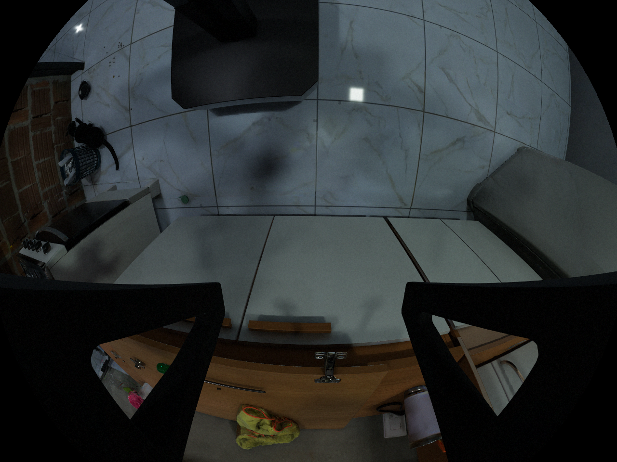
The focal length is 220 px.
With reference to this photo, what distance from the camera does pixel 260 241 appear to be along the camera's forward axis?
802 mm

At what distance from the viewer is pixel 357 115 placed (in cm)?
95.1

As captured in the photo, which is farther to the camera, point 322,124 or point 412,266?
point 322,124

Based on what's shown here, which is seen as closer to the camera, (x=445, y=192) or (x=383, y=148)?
(x=383, y=148)

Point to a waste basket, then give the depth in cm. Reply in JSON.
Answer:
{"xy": [81, 165], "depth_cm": 81.0}

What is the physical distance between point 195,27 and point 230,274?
98.0 centimetres

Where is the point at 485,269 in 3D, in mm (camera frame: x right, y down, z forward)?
(660, 145, 626)

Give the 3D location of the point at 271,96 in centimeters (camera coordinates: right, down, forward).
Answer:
(-13.6, -50.0, 70.1)

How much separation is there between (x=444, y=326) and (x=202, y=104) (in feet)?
3.587

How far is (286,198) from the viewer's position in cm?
115.8

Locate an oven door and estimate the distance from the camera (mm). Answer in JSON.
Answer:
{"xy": [78, 224], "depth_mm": 589}

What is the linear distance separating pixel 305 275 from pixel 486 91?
1.440 meters

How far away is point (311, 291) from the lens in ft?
1.894

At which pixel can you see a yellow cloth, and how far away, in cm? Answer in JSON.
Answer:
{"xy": [263, 427], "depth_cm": 42.4}

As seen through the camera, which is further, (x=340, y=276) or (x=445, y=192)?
(x=445, y=192)

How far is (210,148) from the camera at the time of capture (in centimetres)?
102.2

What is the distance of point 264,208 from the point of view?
1.186 metres

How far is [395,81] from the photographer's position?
85.4 cm

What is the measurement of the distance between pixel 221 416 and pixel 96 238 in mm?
868

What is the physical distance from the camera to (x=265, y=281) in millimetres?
609

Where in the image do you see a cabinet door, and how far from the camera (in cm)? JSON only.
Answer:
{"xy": [356, 278], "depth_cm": 62.6}
